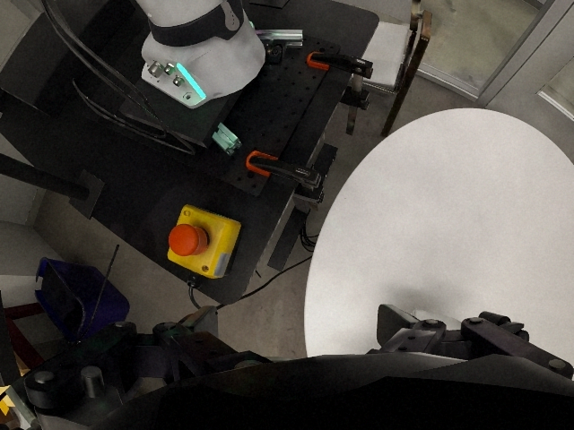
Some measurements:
* **the point at (569, 255) / the emergency stop button @ (182, 236) distance:** 83.8 centimeters
* **depth reading for the emergency stop button @ (182, 236):** 29.5 centimeters
* **the point at (415, 92)-the point at (334, 345) closer to camera:** the point at (334, 345)
